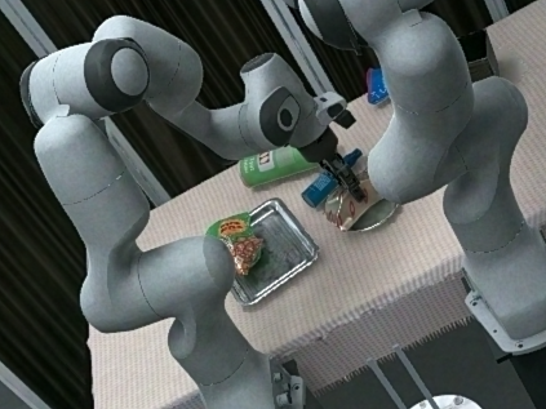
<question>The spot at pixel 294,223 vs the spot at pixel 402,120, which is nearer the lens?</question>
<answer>the spot at pixel 402,120</answer>
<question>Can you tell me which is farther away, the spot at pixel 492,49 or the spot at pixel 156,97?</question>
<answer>The spot at pixel 492,49 is the more distant one.</answer>
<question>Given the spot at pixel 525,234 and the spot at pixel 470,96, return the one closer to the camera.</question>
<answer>The spot at pixel 470,96 is nearer.</answer>
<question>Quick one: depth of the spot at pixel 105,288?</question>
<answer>Looks like 5.1 ft.</answer>
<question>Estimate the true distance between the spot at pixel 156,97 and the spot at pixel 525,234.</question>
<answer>Just about 2.0 ft.</answer>
